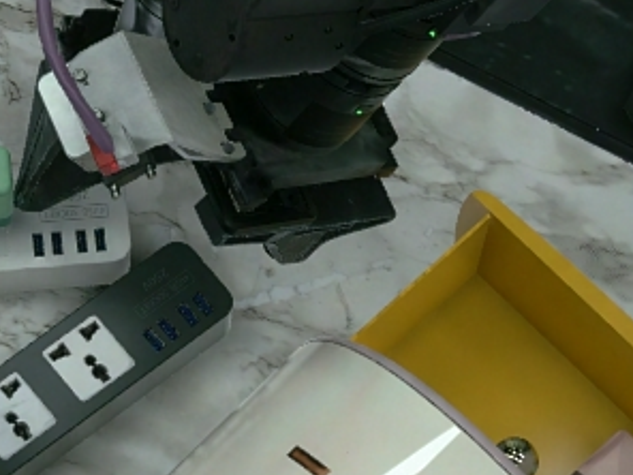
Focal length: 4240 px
I want to know how far the pink plug at (606, 473) is from the black power strip at (37, 422). Give it in metres. Answer in a sentence. The distance of the pink plug at (606, 473) from the black power strip at (37, 422) is about 0.29 m.
Could you estimate how far the black power strip at (37, 422) is from the camera (metres)? Answer in a sentence. From where the picture was taken, the black power strip at (37, 422) is about 2.10 m away.
What depth would a depth sensor at the camera report for the pink plug at (606, 473) (metres)? Answer in a sentence. Measured from the camera, the pink plug at (606, 473) is 1.99 m away.
